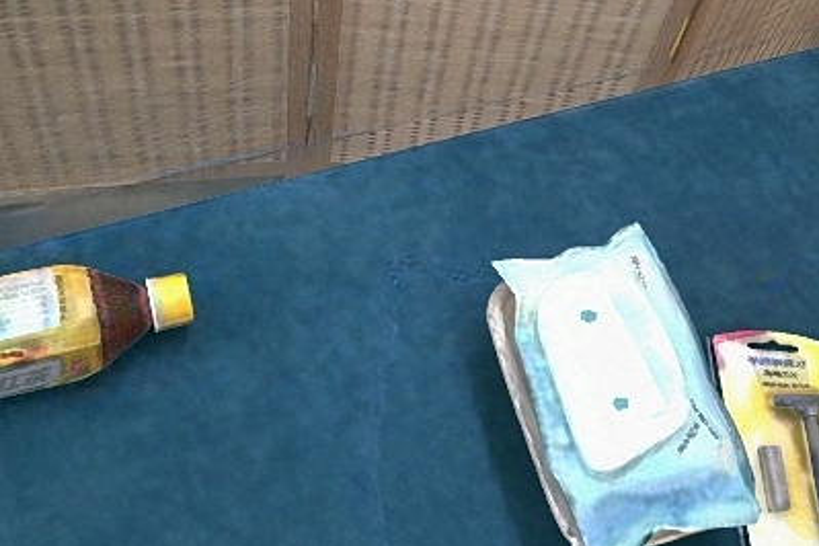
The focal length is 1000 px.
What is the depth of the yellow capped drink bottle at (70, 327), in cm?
59.8
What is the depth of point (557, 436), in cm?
57.6
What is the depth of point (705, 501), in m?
0.572
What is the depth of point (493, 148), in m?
0.790
